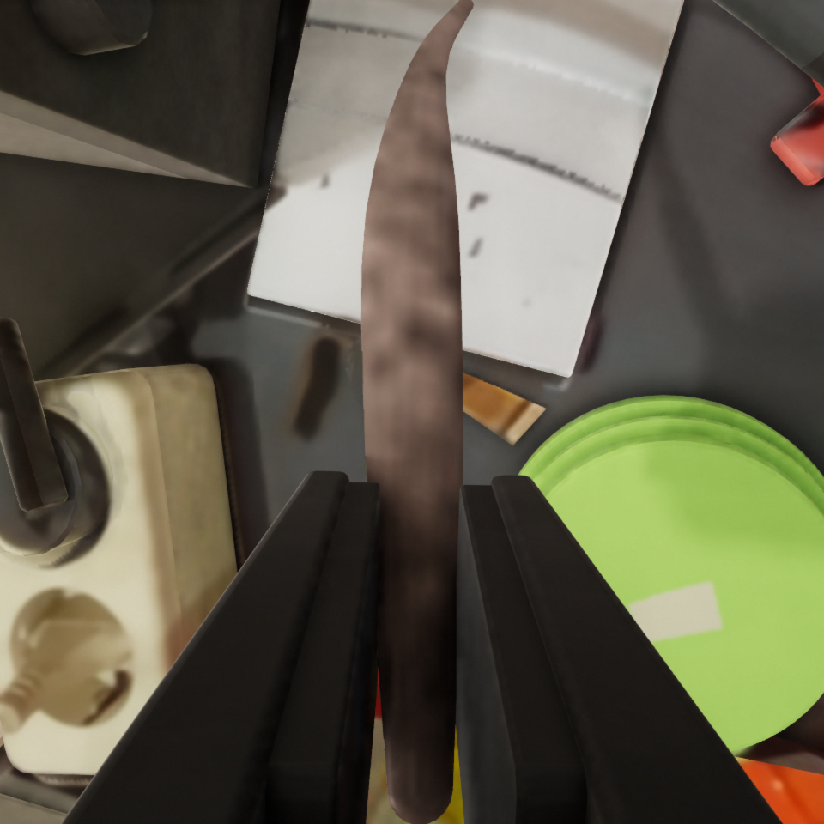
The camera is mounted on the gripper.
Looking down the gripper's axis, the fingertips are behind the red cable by 9.4 cm.
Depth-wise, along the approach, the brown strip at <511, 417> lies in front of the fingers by 11.1 cm.
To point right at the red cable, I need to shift 8.7 cm to the right and 5.9 cm up.
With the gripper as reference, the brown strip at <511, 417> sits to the right.
